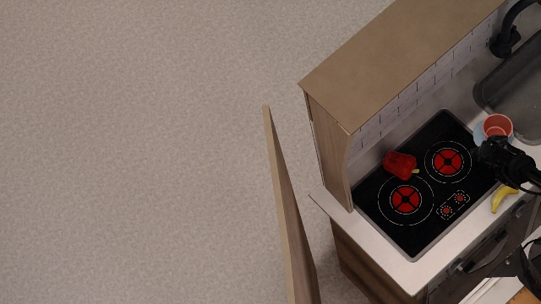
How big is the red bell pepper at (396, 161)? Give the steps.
Physical size: about 6.9 cm
Endpoints: (385, 155), (416, 173)
Apparent size = sqrt((416 - 385)^2 + (173 - 155)^2) = 36 px
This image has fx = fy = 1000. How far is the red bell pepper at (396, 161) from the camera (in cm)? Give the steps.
Distance = focal length * physical size / apparent size = 1000 * 6.9 / 36 = 191.7 cm
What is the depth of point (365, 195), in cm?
195.9
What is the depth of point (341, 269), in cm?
246.6
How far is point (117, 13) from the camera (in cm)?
289.0
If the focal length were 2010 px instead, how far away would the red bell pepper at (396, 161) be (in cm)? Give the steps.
Distance = focal length * physical size / apparent size = 2010 * 6.9 / 36 = 385.2 cm
